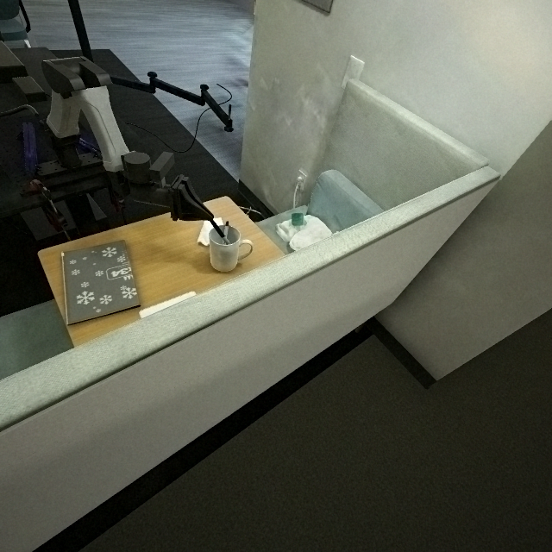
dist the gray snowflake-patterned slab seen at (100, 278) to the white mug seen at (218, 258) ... 33.0 centimetres
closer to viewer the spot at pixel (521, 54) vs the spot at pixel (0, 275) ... The spot at pixel (521, 54)
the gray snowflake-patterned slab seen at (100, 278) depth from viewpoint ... 86.0 centimetres
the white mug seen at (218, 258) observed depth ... 90.0 centimetres
